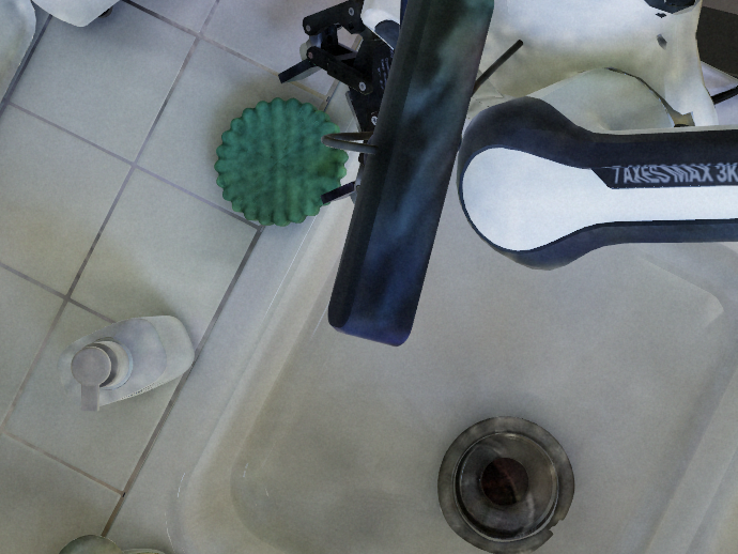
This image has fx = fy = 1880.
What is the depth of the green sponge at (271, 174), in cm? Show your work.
Real size ≈ 9.7 cm
Opposite edges: (245, 217), (315, 107)
Size in pixels = sqrt((315 - 245)^2 + (217 - 107)^2) = 130 px
Distance from the camera = focal length * real size / size in pixels = 1880 * 9.7 / 130 = 140.3 cm
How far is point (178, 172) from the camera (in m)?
1.436
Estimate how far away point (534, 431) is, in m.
1.598
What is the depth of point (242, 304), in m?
1.423
